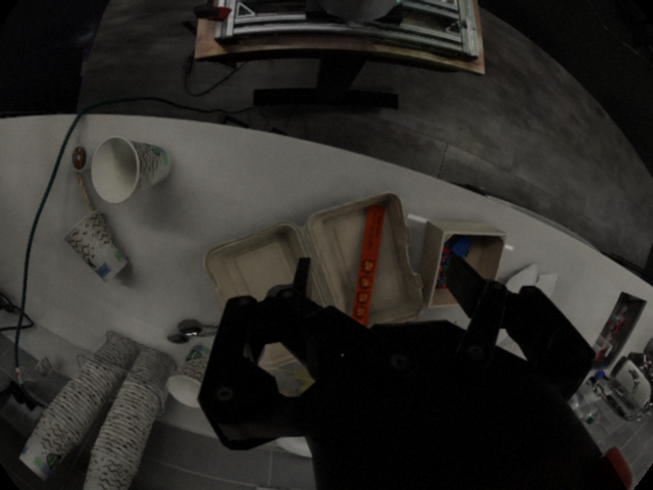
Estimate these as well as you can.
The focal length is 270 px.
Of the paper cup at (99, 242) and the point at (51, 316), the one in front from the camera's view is the paper cup at (99, 242).
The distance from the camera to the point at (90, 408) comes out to 12 in.
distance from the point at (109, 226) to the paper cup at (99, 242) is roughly 2 in
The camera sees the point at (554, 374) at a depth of 3 in.
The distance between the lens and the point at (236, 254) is 16 in.
